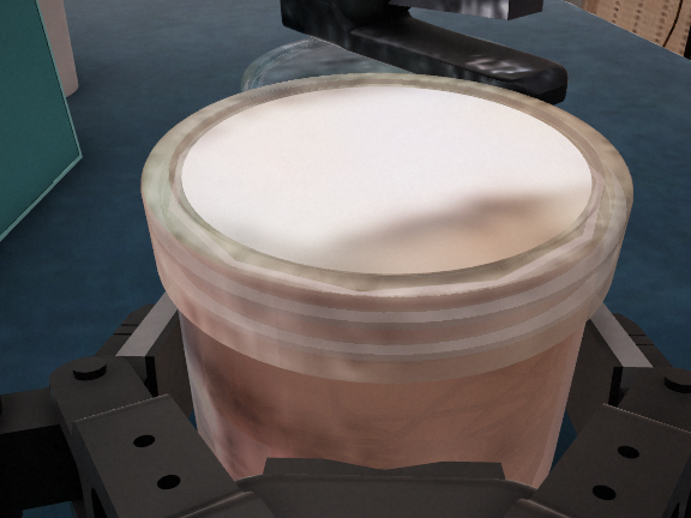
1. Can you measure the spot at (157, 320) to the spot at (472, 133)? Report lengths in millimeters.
Around 69 millimeters.
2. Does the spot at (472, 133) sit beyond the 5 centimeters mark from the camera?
yes
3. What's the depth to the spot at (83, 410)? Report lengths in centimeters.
9.6 centimeters, roughly.
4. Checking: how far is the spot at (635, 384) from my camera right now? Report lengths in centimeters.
It's about 10.2 centimeters away.
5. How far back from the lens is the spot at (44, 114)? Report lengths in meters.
Somewhere near 0.295 meters.
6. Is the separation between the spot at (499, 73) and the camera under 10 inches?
yes
